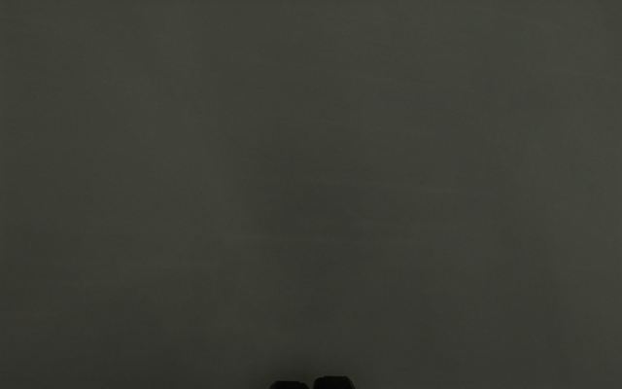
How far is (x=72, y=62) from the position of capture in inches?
5.42

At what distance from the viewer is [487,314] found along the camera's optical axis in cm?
17.2

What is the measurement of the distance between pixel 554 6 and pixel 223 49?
0.389 feet

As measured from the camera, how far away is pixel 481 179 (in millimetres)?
182

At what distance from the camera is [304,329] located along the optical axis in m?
0.147

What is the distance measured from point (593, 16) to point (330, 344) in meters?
0.149

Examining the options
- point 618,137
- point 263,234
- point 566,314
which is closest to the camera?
point 263,234

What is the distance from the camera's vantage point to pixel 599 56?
0.717 feet

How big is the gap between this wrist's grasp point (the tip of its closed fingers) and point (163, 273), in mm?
43

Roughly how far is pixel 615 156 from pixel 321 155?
107mm

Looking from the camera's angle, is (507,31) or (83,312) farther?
(507,31)

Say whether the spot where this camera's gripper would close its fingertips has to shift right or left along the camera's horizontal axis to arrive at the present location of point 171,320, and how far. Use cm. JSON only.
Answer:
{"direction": "left", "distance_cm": 2.8}

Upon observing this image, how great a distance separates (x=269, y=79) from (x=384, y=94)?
33 mm

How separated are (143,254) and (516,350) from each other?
100mm

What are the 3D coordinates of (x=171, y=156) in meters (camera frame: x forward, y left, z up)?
(0.143, 0.030, 0.008)

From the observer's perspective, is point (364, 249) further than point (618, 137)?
No

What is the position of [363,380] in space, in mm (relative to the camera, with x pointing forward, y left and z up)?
(151, -12, -42)

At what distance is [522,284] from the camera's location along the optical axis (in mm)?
179

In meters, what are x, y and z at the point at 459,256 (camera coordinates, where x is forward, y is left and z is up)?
(0.172, -0.038, -0.016)

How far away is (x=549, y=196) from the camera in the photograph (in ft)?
0.630

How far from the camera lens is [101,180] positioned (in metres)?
0.135

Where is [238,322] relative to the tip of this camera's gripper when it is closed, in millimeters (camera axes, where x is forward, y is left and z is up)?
(23, 15, 14)

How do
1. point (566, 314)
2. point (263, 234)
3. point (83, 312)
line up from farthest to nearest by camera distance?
point (566, 314)
point (263, 234)
point (83, 312)

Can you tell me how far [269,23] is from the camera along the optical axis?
162mm
